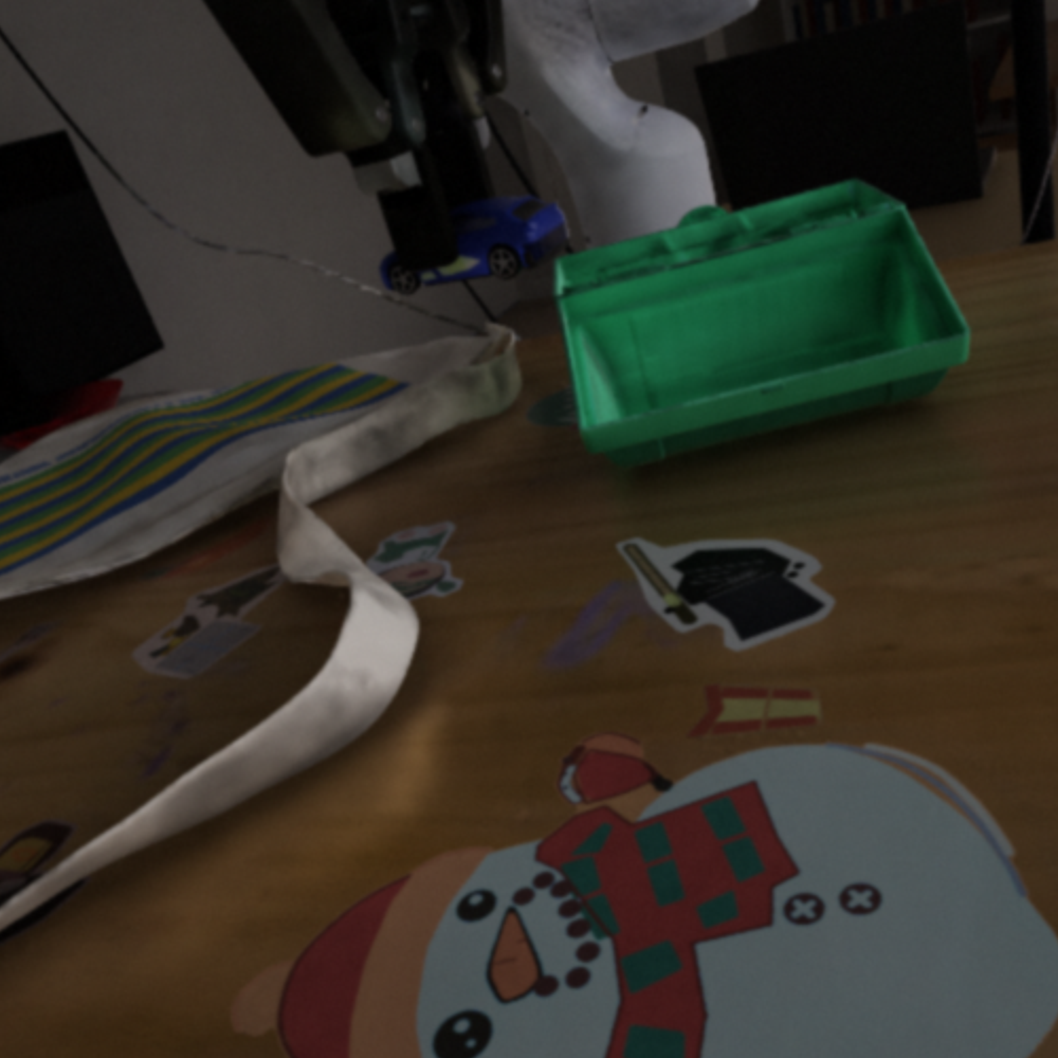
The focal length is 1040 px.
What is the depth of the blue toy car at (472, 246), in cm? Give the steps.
Physical size ≈ 2.6 cm
Opposite edges: (466, 203), (477, 278)
Apparent size = √((477 − 466)² + (278 − 203)²) = 76 px
Distance from the camera = focal length × physical size / apparent size = 1040 × 2.6 / 76 = 35.6 cm
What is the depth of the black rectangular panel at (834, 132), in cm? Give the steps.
Physical size ≈ 35.6 cm
Opposite edges: (719, 162), (973, 97)
Apparent size = √((973 − 719)² + (162 − 97)²) = 262 px
Distance from the camera = focal length × physical size / apparent size = 1040 × 35.6 / 262 = 141.3 cm
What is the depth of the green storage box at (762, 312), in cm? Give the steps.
Physical size ≈ 14.0 cm
Opposite edges: (567, 361), (937, 270)
Apparent size = √((937 − 567)² + (361 − 270)²) = 381 px
Distance from the camera = focal length × physical size / apparent size = 1040 × 14.0 / 381 = 38.2 cm
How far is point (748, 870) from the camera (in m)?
0.207
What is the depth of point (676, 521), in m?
0.350
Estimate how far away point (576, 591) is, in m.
0.326
